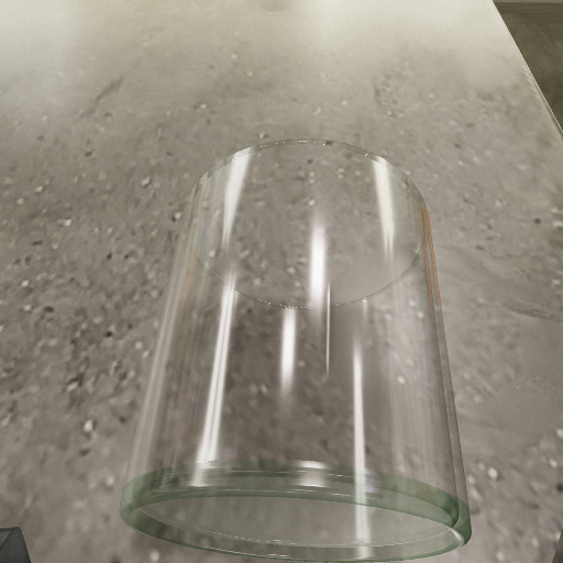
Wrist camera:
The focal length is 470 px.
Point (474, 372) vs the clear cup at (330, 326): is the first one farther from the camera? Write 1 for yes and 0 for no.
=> 1
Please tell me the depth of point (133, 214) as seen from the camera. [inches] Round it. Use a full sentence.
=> Seen from the camera, point (133, 214) lies at a depth of 9 inches.
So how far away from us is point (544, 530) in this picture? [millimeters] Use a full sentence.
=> The estimated depth of point (544, 530) from the camera is 137 millimeters.
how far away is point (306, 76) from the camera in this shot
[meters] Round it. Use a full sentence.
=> Seen from the camera, point (306, 76) lies at a depth of 0.31 meters.
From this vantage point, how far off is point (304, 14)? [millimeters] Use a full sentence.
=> The z-distance from the camera to point (304, 14) is 376 millimeters.
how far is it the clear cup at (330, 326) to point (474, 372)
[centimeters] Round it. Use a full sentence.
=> The clear cup at (330, 326) and point (474, 372) sit about 10 centimeters from each other.
